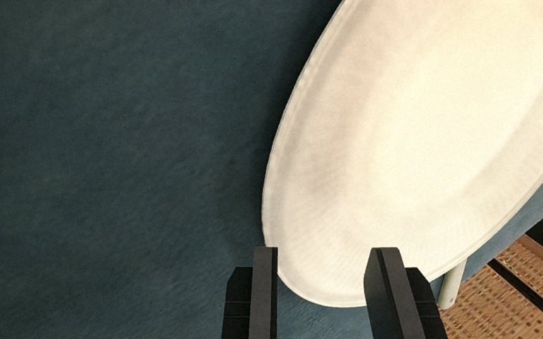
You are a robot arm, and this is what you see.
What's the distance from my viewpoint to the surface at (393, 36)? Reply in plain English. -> The surface at (393, 36) has a depth from the camera of 4.5 in.
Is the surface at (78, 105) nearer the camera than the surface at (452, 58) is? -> Yep.
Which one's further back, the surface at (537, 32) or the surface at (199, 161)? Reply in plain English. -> Between the surface at (537, 32) and the surface at (199, 161), the object deeper in the scene is the surface at (537, 32).
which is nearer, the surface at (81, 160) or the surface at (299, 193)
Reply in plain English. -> Looking at the surface at (81, 160) and the surface at (299, 193), the camera sits closer to the surface at (81, 160).
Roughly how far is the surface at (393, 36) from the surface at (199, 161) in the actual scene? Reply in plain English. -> The distance separating the surface at (393, 36) and the surface at (199, 161) is roughly 2.5 in.
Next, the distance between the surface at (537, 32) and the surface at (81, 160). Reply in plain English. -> The distance from the surface at (537, 32) to the surface at (81, 160) is 6.8 in.
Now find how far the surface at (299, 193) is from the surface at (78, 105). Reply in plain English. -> The Euclidean distance from the surface at (78, 105) to the surface at (299, 193) measures 2.7 in.
